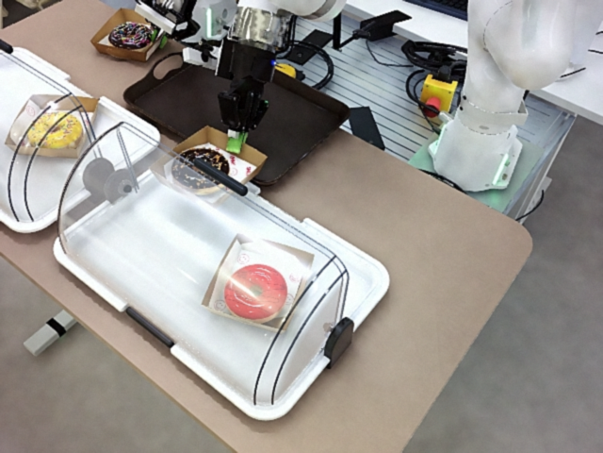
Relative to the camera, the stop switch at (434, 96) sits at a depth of 134.9 cm.
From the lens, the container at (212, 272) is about 71.7 cm away.
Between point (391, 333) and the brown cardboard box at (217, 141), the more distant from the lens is the brown cardboard box at (217, 141).
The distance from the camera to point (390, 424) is 77.2 cm.
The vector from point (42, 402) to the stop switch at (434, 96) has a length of 138.1 cm.
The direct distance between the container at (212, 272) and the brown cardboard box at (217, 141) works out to 35.2 cm.
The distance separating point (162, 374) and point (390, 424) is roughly 31.8 cm.
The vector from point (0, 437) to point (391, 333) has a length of 131.0 cm.
